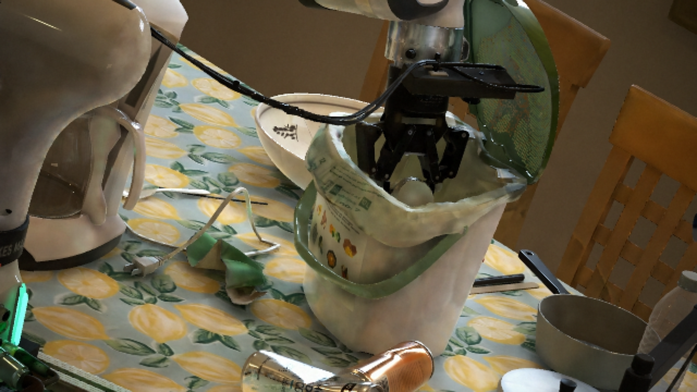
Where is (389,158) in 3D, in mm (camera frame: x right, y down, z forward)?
(48, -44, 2761)

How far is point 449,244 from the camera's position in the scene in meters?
2.71

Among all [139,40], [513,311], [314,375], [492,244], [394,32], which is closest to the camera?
[139,40]

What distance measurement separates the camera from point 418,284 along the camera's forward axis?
274.6 centimetres

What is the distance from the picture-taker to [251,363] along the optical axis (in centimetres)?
257.5

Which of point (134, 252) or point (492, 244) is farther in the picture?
point (492, 244)

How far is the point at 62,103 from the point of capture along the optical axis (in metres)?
2.12

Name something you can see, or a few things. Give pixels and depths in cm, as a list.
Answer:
- pale green container (398, 227): 268.4 cm
- chair (661, 124): 338.3 cm
- green cloth (227, 259): 286.9 cm

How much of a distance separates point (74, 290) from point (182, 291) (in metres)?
0.14

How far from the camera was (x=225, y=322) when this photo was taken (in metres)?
2.77

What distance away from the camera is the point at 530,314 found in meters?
3.05

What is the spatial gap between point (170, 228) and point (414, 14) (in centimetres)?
50.2

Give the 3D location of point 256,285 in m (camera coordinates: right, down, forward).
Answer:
(-0.112, 0.109, 2.889)

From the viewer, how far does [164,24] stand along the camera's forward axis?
273.0cm

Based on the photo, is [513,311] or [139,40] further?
[513,311]

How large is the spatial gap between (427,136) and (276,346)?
30.2cm

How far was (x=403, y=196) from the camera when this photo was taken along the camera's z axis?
2768mm

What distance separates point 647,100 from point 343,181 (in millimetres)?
794
